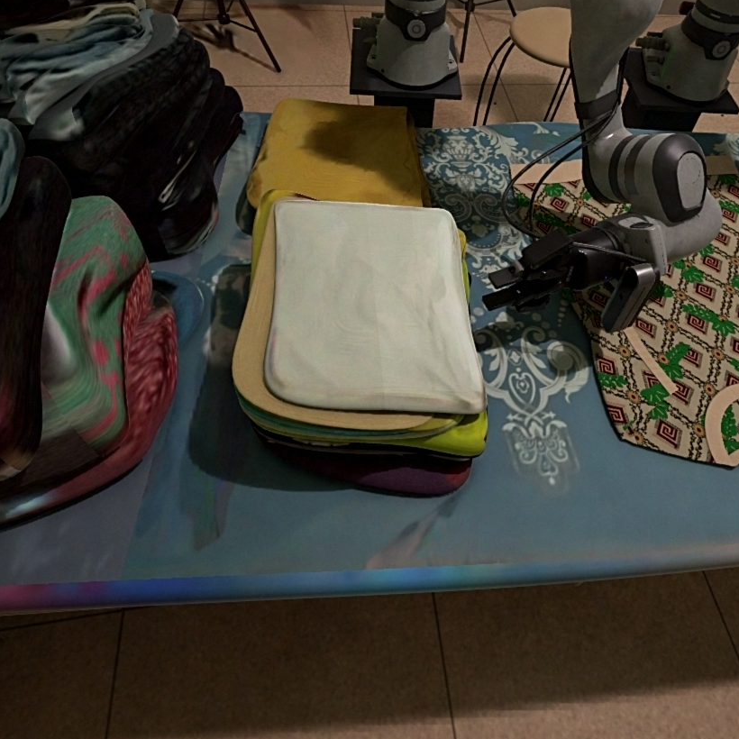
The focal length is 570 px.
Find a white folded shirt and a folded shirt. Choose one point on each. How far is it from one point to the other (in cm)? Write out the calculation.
White folded shirt: at (329, 347), depth ≈ 62.9 cm
Folded shirt: at (404, 436), depth ≈ 62.1 cm
Offset in the image plane ≈ 12.7 cm
Depth offset = 62.9 − 62.1 = 0.8 cm
Total distance = √(offset in the image plane² + depth offset²) = √(12.7² + 0.8²) = 12.7 cm
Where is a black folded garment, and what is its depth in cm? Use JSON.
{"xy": [165, 177], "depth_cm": 79.8}
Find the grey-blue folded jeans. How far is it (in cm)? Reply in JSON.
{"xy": [8, 102], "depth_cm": 64.1}
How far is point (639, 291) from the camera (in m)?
0.691
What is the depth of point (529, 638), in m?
0.981
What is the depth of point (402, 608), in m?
0.989
